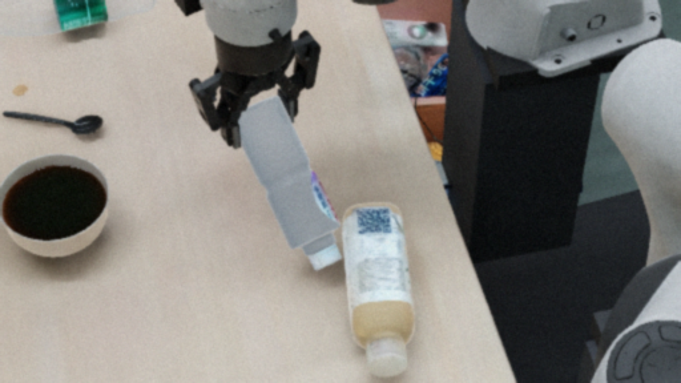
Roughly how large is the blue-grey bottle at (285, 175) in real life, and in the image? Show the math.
Physical span ≈ 16.2 cm
Endpoints: (252, 105), (321, 249)
Apparent span = √((321 − 252)² + (249 − 105)²) = 160 px
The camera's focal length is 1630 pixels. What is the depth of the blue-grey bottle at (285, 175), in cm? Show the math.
Distance from the camera = focal length × physical span / apparent span = 1630 × 16.2 / 160 = 165.0 cm
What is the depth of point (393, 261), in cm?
162.1
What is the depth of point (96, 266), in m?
1.70
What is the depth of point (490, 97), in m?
1.88
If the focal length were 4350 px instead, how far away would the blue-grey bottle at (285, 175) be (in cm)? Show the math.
Distance from the camera = focal length × physical span / apparent span = 4350 × 16.2 / 160 = 440.4 cm
